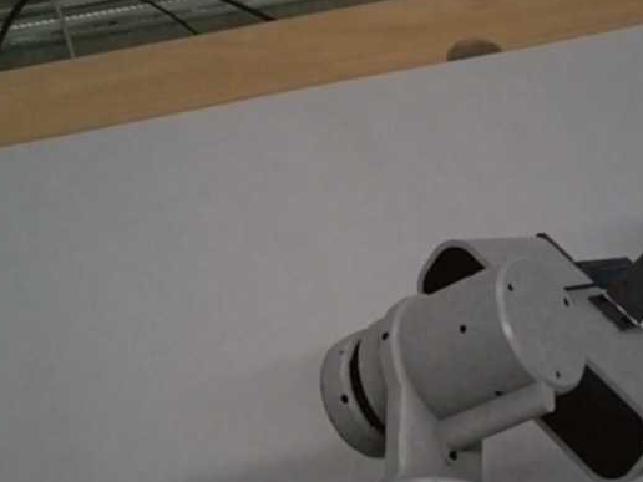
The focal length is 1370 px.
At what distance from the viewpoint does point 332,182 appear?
1.073 m

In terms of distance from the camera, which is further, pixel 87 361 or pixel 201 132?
pixel 201 132

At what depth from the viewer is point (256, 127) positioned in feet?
3.627

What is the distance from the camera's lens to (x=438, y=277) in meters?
0.758

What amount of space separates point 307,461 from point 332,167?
0.254 m

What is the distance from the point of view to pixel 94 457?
94.2 cm

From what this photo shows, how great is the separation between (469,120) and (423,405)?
56.7 cm

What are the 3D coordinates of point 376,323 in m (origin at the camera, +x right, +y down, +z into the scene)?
(0.024, 0.036, 0.600)

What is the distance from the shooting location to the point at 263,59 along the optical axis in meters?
1.177

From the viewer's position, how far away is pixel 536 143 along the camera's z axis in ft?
3.578

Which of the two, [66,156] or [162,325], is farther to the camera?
[66,156]

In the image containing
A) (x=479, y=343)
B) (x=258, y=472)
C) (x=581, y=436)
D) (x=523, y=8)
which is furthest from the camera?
(x=523, y=8)

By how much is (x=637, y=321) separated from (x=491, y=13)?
50.3 cm

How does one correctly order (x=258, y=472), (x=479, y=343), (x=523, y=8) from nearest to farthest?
1. (x=479, y=343)
2. (x=258, y=472)
3. (x=523, y=8)

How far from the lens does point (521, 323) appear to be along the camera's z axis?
21.55 inches

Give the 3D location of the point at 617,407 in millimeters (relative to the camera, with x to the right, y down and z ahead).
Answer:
(150, 85, 693)

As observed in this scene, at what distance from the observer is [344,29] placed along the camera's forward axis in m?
1.195

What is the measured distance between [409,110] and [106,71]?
0.863ft

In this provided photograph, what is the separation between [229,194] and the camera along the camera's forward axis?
1068 millimetres

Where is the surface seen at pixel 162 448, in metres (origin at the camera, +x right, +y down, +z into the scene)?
(-0.109, 0.143, 0.944)

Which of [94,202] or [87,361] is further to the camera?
[94,202]

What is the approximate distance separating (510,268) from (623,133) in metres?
0.570
